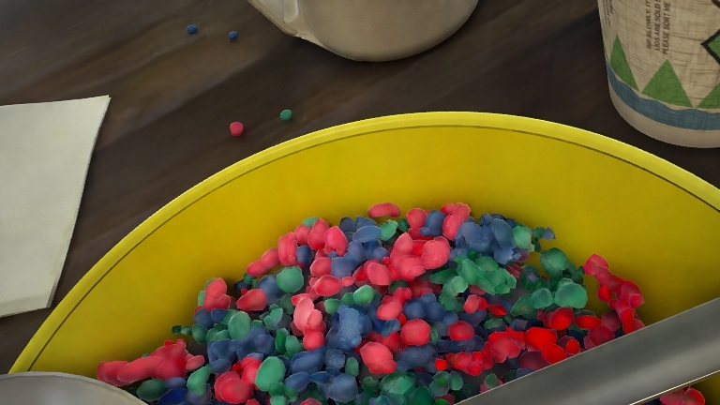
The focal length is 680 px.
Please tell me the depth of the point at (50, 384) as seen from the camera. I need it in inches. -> 5.5
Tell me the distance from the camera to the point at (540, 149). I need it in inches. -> 6.2
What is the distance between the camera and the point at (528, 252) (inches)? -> 6.6
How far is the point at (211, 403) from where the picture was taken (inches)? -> 6.3
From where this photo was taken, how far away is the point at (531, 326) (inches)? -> 6.6
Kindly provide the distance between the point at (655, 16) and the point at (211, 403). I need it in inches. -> 6.0
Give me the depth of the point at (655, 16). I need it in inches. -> 7.2
